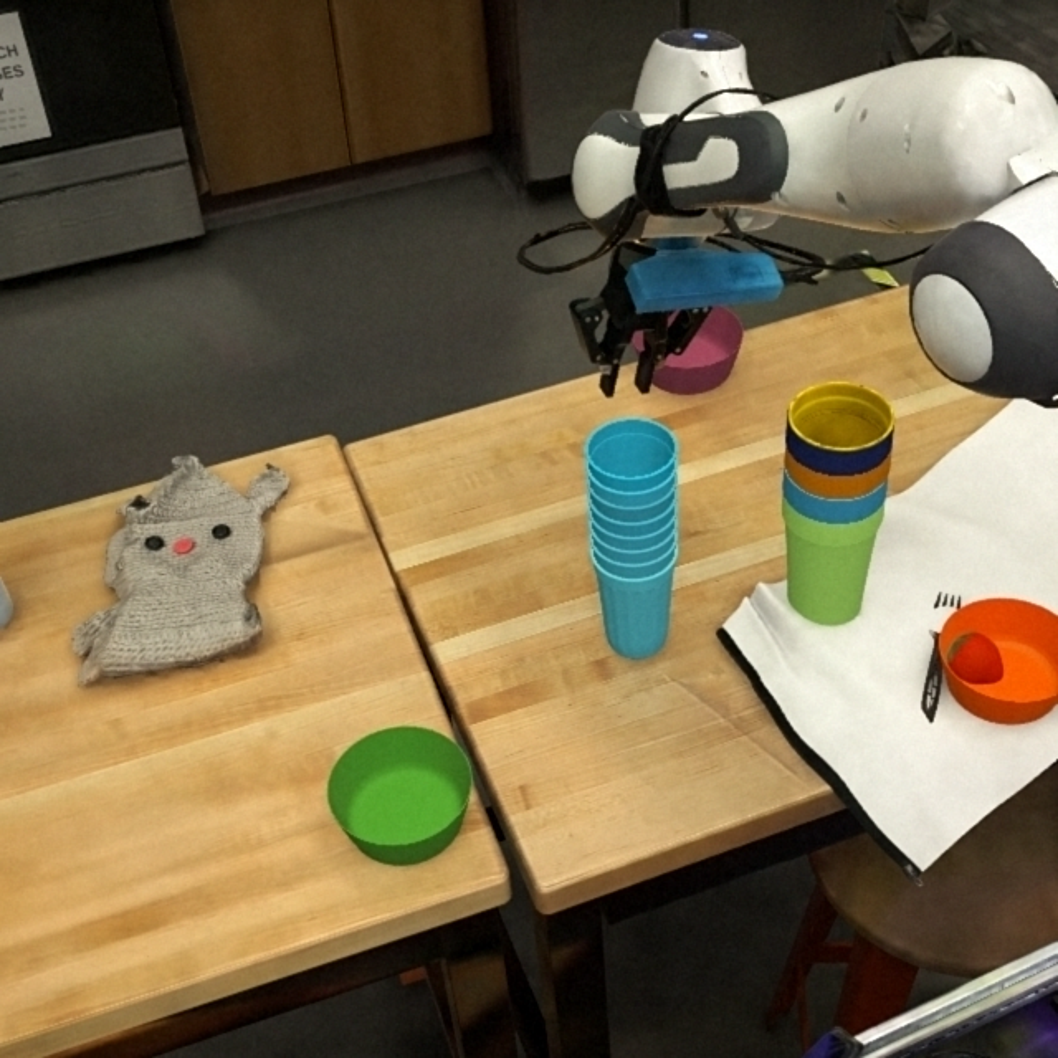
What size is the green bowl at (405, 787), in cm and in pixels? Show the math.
Real size: about 12.1 cm
Edge pixels: (353, 842), (453, 742)
Size in the image = sqrt((453 - 353)^2 + (842 - 742)^2) = 141 px
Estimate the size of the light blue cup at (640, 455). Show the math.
Real size: about 7.7 cm
Edge pixels: (585, 455), (676, 455)
Size in the image = 676 - 585 = 91 px
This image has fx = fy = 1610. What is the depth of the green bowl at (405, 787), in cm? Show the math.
Distance = focal length * real size / size in the image = 1610 * 12.1 / 141 = 138.2 cm
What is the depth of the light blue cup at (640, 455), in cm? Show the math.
Distance = focal length * real size / size in the image = 1610 * 7.7 / 91 = 136.2 cm
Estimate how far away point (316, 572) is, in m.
1.567
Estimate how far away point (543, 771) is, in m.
1.376
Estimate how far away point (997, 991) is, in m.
1.238
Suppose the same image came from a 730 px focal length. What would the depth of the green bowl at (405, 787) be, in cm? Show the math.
Distance = focal length * real size / size in the image = 730 * 12.1 / 141 = 62.6 cm
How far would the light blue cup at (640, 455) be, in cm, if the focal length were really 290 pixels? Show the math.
Distance = focal length * real size / size in the image = 290 * 7.7 / 91 = 24.5 cm
